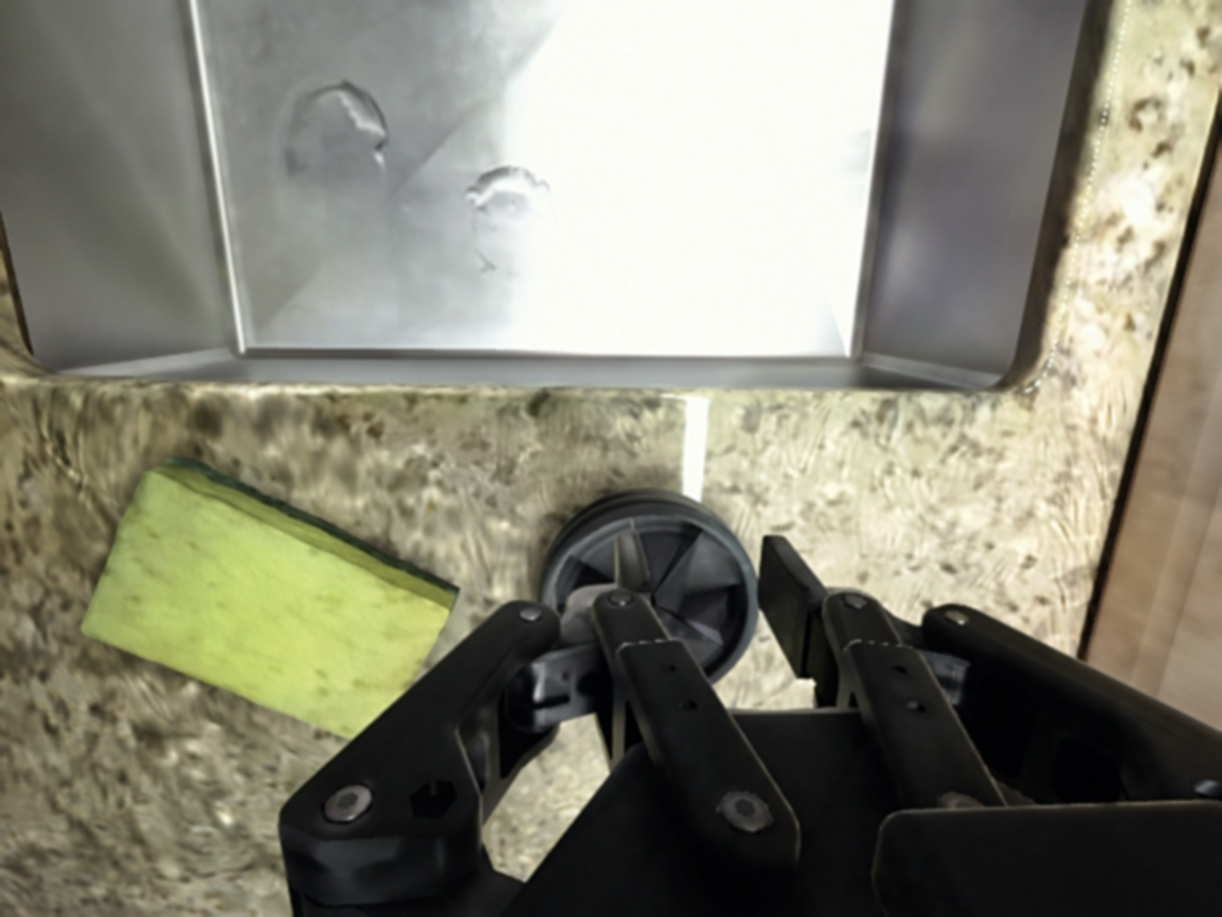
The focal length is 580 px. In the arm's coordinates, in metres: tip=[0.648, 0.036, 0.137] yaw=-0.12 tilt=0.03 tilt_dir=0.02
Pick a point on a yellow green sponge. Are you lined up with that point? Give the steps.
Yellow green sponge: at (287, 610)
Spot straight below the gripper: (673, 511)
Error right in the picture ≈ -0.141 m
Error up in the picture ≈ -0.040 m
Picture right, in the arm's axes = (cos(yaw), sin(yaw)) = (cos(-0.12), sin(-0.12)) = (0.993, -0.120)
Picture up, in the arm's axes = (-sin(yaw), cos(yaw)) = (0.120, 0.993)
Move = error right · picture right + error up · picture up = -0.141 · (0.993, -0.120) + (-0.040) · (0.120, 0.993) = (-0.145, -0.023) m
Target = tip + move = (0.648, 0.036) + (-0.145, -0.023) = (0.503, 0.013) m
Distance to move = √((-0.145)² + (-0.023)²) = 0.147 m
Lined up (within 0.02 m)? 0.147 ≥ 0.02, so no
